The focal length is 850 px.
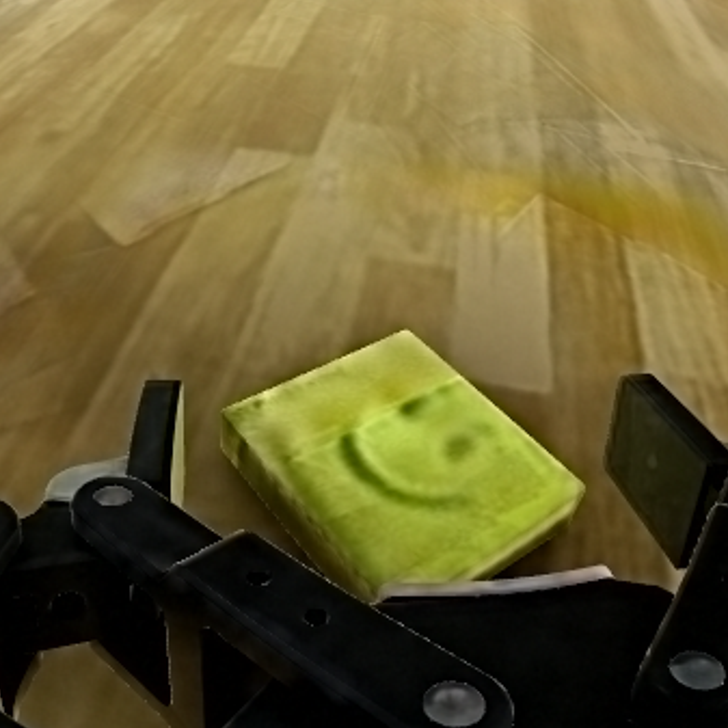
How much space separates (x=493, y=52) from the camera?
1.232 ft

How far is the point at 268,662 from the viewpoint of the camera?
8.4cm

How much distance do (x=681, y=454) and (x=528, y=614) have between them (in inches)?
2.22

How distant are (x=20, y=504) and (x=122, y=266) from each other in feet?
0.282

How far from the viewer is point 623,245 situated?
10.38 inches

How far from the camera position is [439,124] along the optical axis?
12.35 inches

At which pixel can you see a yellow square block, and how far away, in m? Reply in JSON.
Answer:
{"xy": [456, 478], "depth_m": 0.169}

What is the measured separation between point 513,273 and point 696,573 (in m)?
0.160

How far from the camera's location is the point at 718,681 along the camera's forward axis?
0.256 feet

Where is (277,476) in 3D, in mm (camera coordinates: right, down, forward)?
(-17, 22, 165)

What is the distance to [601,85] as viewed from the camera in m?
0.360

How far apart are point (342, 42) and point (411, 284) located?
182 mm

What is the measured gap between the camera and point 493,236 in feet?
0.852

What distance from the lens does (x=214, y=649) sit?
9.5 centimetres

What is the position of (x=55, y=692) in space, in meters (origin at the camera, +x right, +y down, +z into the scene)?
(-0.053, 0.061, 0.138)
